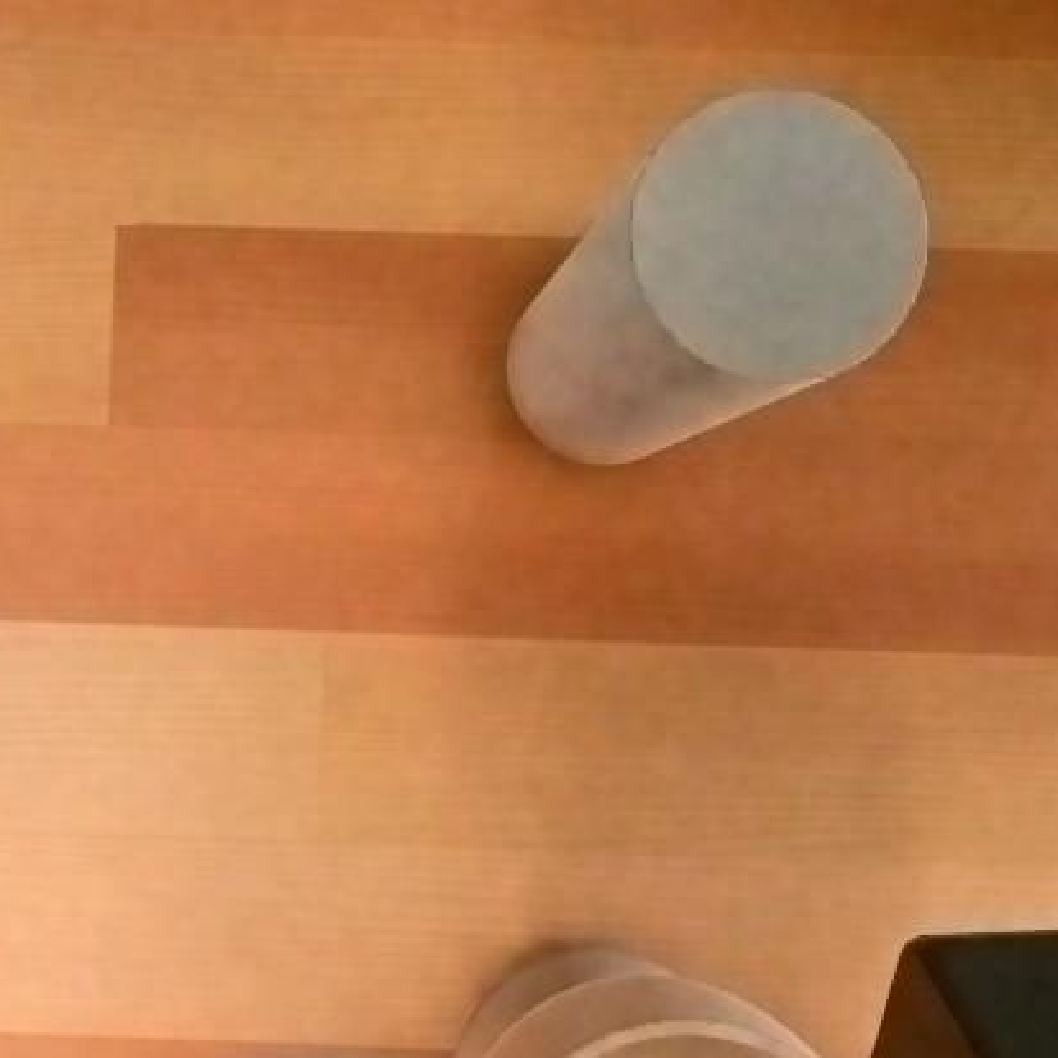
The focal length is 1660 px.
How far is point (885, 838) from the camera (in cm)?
24.2
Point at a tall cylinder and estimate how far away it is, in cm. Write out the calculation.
Pixel: (785, 221)
Edges: (653, 148), (763, 405)
Apparent size = sqrt((763 - 653)^2 + (405 - 148)^2) = 280 px
Actual size: about 2.9 cm
Distance from the camera = focal length * actual size / apparent size = 1660 * 2.9 / 280 = 17.2 cm
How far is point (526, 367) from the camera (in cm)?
22.8
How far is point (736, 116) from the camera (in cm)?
15.9
